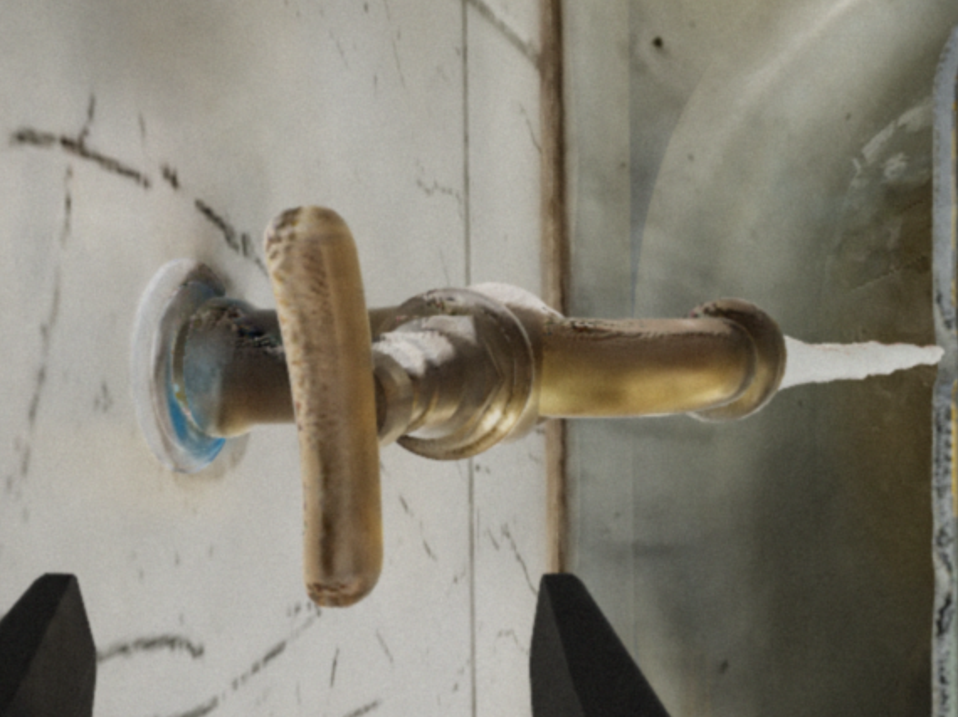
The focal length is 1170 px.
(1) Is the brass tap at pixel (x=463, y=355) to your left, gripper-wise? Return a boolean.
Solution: false
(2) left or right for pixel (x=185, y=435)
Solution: Left for pixel (x=185, y=435).
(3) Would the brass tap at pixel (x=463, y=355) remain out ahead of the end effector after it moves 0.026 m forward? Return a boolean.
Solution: true
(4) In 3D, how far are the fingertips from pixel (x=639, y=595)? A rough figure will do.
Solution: That's about 0.43 m.
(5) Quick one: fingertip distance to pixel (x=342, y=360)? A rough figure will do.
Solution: About 0.03 m from pixel (x=342, y=360).
